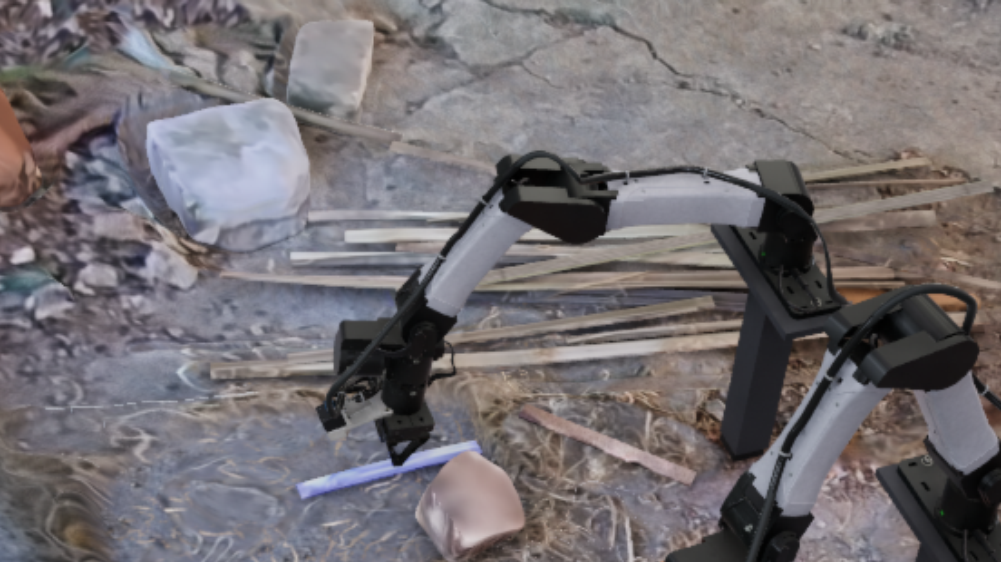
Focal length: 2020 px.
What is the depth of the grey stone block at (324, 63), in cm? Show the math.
True span ≈ 14.0 cm
Opposite edges: (292, 56), (371, 73)
Span in the image = sqrt((371 - 292)^2 + (73 - 56)^2) = 81 px
Distance from the camera = focal length * true span / span in the image = 2020 * 14.0 / 81 = 349.1 cm
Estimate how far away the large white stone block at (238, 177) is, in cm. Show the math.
True span ≈ 22.9 cm
Opposite edges: (164, 195), (308, 162)
Span in the image = sqrt((308 - 164)^2 + (195 - 162)^2) = 148 px
Distance from the camera = focal length * true span / span in the image = 2020 * 22.9 / 148 = 312.6 cm
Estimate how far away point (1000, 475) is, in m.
2.173
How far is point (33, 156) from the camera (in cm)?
314.4
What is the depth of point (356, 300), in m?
3.041
